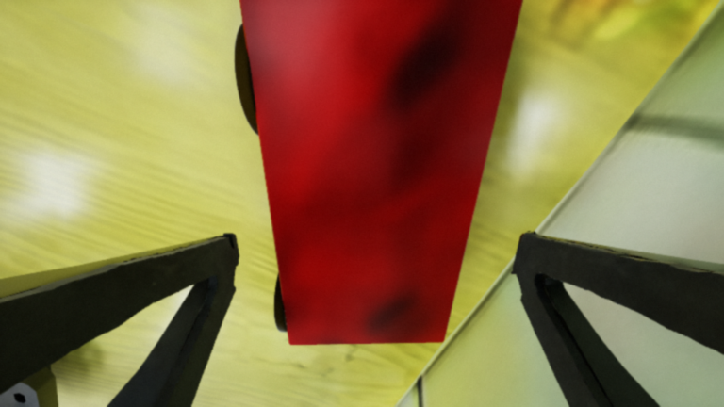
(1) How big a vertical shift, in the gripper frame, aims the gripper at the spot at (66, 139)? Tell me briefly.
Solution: 2.5 cm up.
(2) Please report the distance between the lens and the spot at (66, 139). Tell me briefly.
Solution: Close to 12.6 cm.
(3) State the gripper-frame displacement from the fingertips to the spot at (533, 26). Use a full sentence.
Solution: It's 6.5 cm to the right, 7.0 cm up and 5.6 cm forward.
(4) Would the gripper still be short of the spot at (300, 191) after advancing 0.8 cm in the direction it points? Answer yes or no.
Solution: yes
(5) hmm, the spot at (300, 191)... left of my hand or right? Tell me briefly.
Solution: Confirmed: left.
